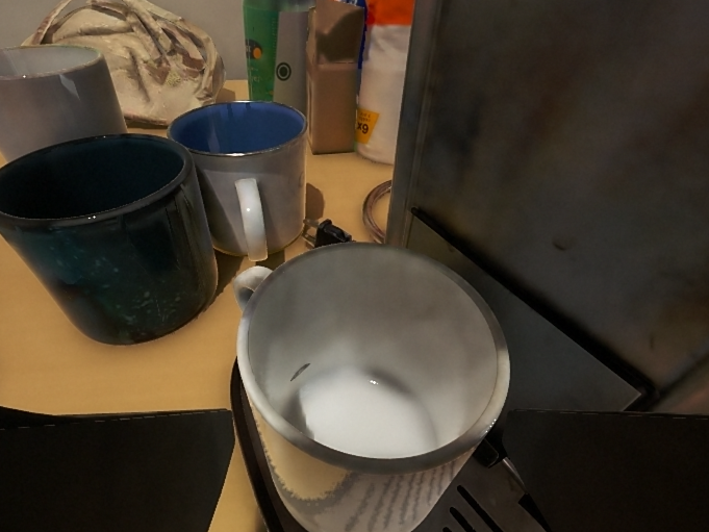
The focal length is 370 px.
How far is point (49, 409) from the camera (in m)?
0.193
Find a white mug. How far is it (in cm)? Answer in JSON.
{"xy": [393, 424], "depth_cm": 16.4}
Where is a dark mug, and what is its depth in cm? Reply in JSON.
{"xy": [129, 241], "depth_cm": 17.7}
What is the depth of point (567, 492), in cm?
7.4
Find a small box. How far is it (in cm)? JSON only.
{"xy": [335, 79], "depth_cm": 37.1}
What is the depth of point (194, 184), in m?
0.205
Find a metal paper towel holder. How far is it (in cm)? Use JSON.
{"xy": [368, 201], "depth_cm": 32.9}
